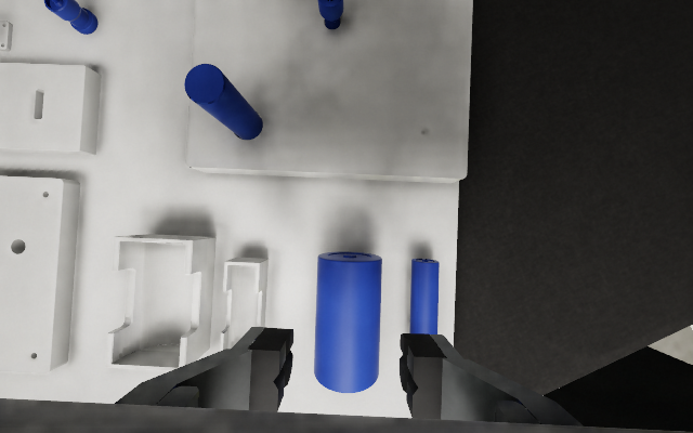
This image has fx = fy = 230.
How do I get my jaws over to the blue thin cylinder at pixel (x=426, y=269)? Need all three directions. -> Right by 4.1 centimeters, up by 2.3 centimeters and forward by 3.4 centimeters
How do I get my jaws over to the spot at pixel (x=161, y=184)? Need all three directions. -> Left by 11.1 centimeters, up by 7.0 centimeters and forward by 4.8 centimeters
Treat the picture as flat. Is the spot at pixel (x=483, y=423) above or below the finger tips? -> Below
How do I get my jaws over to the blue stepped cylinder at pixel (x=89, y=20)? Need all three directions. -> Left by 15.3 centimeters, up by 16.7 centimeters and forward by 4.4 centimeters
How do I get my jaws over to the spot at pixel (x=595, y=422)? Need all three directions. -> Right by 25.0 centimeters, down by 15.6 centimeters and forward by 15.2 centimeters
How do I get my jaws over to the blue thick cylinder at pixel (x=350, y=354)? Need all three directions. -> Right by 0.2 centimeters, down by 1.1 centimeters and forward by 1.6 centimeters
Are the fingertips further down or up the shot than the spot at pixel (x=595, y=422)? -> Up
